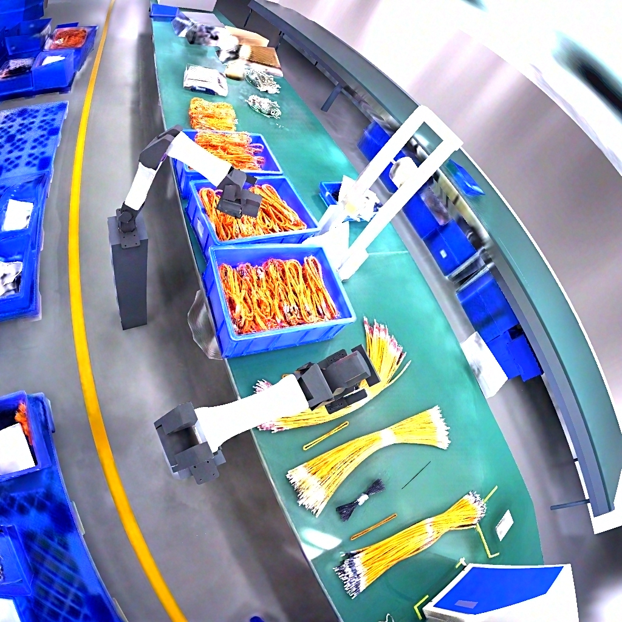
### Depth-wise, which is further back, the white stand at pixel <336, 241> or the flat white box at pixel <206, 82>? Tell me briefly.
the flat white box

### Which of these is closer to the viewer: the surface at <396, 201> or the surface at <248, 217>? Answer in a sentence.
That's the surface at <396, 201>.

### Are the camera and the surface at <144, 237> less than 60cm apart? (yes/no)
No.

